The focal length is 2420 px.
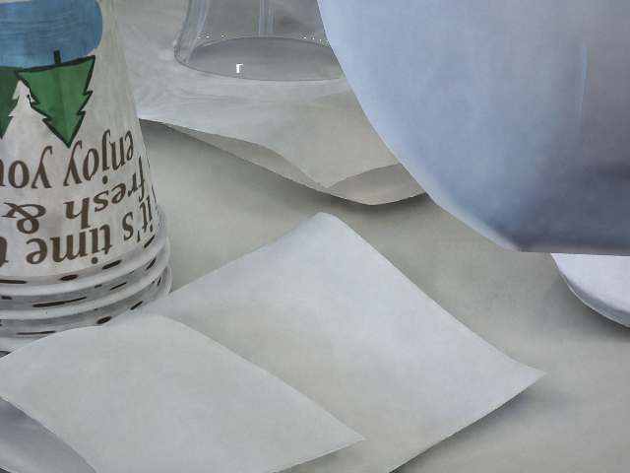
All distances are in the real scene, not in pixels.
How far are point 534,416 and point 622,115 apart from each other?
1.505ft

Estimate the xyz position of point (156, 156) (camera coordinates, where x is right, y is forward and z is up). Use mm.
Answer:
(-62, 936, 31)

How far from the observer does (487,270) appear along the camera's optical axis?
85.0cm

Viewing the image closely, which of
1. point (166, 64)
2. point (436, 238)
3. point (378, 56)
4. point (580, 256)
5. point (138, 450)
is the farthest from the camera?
point (166, 64)

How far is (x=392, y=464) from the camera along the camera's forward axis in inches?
28.87

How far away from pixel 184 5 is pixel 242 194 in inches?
6.49

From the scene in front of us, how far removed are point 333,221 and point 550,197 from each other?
19.89 inches

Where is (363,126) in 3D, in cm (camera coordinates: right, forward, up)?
(1.8, 89.0, 4.0)

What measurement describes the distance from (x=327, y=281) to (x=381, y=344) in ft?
0.110

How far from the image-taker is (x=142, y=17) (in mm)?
1025

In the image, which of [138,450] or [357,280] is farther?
[357,280]

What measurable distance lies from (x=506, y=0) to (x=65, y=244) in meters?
0.493

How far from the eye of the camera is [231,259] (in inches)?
33.88

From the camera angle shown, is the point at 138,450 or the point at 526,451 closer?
the point at 138,450

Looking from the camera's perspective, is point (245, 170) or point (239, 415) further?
point (245, 170)

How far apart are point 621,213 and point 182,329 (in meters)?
0.462

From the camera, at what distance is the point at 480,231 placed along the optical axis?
352mm

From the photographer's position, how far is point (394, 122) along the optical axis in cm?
34.1

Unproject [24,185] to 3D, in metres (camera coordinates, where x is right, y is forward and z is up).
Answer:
(-0.094, 0.783, 0.016)

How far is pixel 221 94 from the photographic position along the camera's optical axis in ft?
3.209

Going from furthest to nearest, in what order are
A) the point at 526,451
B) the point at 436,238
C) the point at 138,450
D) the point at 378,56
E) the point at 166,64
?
1. the point at 166,64
2. the point at 436,238
3. the point at 526,451
4. the point at 138,450
5. the point at 378,56

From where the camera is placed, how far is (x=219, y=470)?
70.0 centimetres

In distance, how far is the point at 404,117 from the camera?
1.103ft
